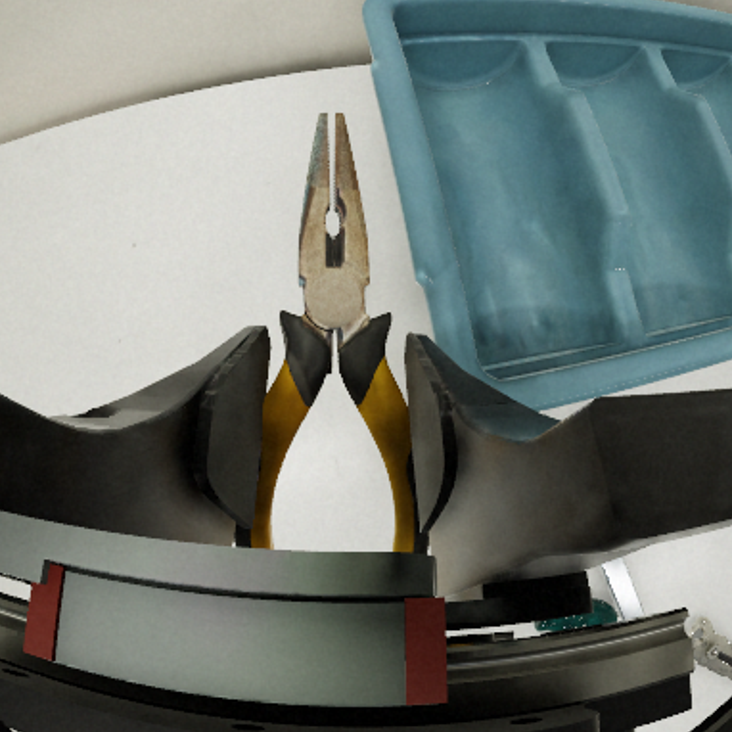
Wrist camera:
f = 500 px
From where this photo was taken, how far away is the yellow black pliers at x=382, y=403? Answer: Around 0.146 meters.
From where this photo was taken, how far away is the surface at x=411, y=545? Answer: Around 0.150 meters.
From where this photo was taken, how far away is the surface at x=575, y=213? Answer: Around 0.320 meters.
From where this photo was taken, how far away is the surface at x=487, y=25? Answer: Around 0.310 meters.
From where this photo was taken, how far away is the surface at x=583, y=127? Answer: Around 0.285 meters.
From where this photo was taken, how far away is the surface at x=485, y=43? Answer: Around 0.321 meters.
